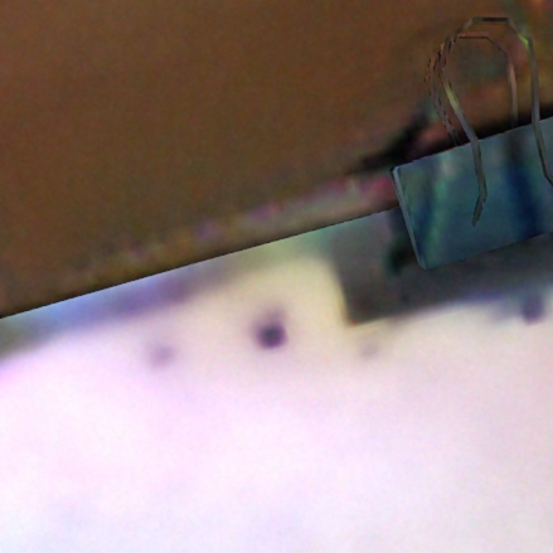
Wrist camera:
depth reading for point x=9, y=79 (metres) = 0.173
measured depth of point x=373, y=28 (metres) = 0.170
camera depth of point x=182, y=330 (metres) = 0.173
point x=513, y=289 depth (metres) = 0.171
